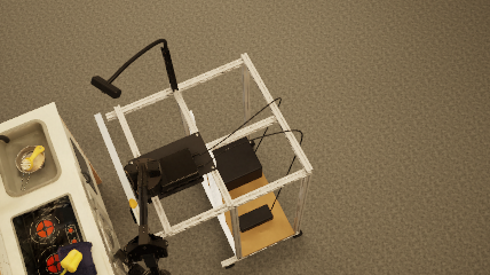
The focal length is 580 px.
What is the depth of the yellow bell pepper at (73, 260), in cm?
157.8
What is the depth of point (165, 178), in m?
1.693
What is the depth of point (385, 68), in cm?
264.5
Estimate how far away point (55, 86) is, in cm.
276.8
